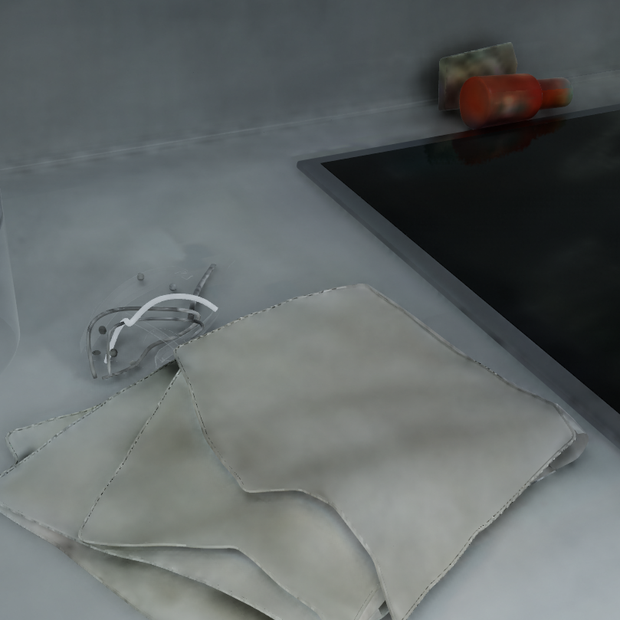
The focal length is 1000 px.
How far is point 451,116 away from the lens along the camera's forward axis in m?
0.660

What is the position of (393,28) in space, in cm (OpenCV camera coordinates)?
(5.2, -17.4, 62.9)

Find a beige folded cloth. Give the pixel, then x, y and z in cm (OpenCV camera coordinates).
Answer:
(214,513), at (-3.2, 6.7, 32.7)

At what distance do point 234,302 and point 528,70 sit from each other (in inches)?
13.73

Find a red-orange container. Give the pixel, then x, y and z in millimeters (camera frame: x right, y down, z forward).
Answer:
(512,99), at (125, -130, 630)

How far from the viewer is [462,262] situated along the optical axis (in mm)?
498

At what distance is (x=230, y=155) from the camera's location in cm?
58.6

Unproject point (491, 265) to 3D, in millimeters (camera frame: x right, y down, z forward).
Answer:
(89, -22, 498)

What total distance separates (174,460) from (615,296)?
0.795ft

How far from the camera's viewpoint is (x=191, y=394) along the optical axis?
37.5 centimetres

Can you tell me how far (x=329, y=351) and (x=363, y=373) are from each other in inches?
0.78

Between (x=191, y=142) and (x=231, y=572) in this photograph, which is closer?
(x=231, y=572)

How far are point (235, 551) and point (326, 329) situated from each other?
121 mm

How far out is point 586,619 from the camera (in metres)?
0.328

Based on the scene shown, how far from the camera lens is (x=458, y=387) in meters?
0.386

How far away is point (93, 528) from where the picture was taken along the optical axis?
329mm

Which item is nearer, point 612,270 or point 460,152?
point 612,270

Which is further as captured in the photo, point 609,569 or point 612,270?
point 612,270

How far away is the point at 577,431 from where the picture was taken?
0.358m
